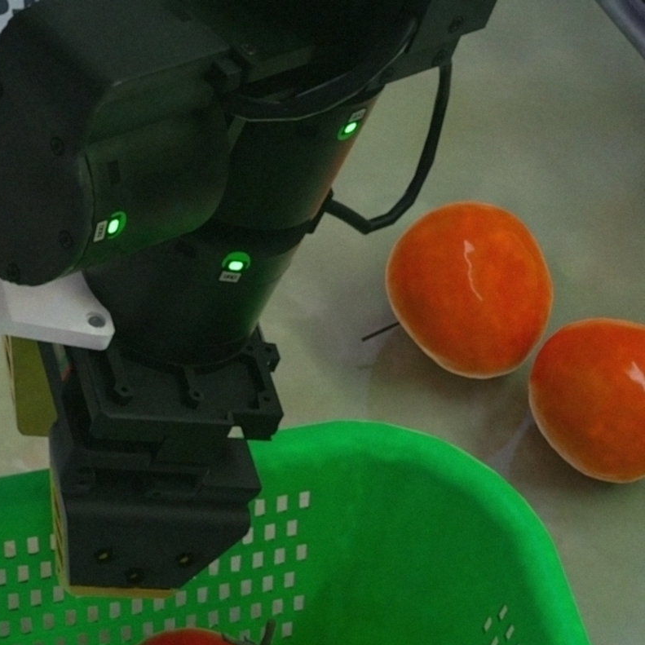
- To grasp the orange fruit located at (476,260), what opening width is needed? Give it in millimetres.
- 60 mm.
